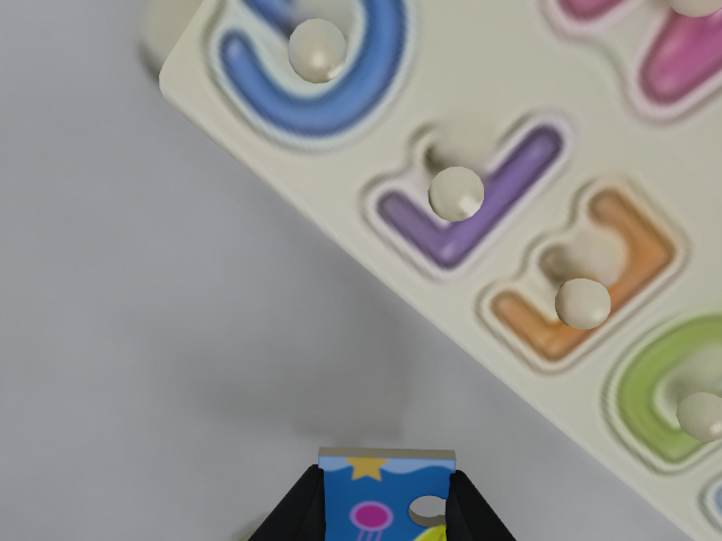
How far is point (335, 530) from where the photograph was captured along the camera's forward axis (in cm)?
10.5

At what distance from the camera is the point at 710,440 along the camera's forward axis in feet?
0.349

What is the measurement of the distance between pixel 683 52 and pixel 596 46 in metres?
0.016

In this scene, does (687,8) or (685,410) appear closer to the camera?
(687,8)

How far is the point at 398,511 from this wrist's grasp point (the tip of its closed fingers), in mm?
5

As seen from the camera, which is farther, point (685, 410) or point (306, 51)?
point (685, 410)

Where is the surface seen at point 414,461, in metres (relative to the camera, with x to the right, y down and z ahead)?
(0.011, 0.039, 0.098)

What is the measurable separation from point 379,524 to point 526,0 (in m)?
0.110

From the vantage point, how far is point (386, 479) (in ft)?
0.327

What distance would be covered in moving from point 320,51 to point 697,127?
0.246ft

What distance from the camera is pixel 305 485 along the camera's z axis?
0.092 m

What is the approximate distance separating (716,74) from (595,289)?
0.046m

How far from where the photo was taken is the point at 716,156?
96 millimetres

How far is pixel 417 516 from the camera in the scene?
105mm

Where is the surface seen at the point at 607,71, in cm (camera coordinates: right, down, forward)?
(4.8, -3.8, 9.3)

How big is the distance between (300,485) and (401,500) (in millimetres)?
24

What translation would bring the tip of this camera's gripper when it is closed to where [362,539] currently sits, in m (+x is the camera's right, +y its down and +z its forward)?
(-0.005, 0.012, 0.001)

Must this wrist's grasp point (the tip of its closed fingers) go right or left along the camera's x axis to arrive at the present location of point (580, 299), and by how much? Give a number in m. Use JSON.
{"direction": "right", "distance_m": 0.039}

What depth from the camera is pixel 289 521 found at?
78 millimetres

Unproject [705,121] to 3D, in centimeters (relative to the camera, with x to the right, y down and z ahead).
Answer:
(6.8, -2.9, 9.4)

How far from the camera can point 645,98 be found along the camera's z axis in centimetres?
9.4

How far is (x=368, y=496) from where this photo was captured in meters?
0.102

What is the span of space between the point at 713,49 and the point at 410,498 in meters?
0.106
